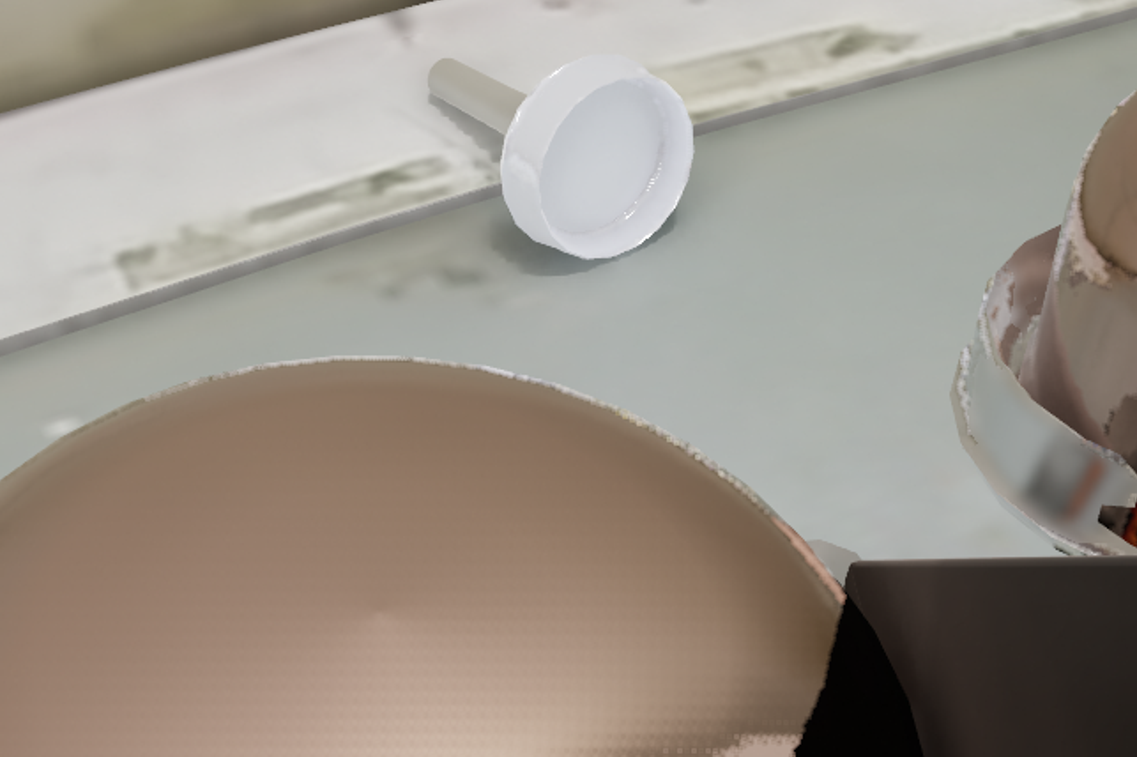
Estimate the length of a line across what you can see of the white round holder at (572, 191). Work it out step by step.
Physical size: about 4.8 cm
Opposite edges: (559, 67), (563, 250)
Apparent size = sqrt((563 - 559)^2 + (250 - 67)^2) = 183 px
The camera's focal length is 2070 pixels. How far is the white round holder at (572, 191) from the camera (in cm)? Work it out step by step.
Distance = focal length * physical size / apparent size = 2070 * 4.8 / 183 = 54.3 cm
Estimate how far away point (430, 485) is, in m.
0.097
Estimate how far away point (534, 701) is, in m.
0.087
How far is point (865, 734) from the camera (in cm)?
9.0
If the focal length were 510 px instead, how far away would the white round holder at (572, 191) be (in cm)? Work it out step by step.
Distance = focal length * physical size / apparent size = 510 * 4.8 / 183 = 13.4 cm
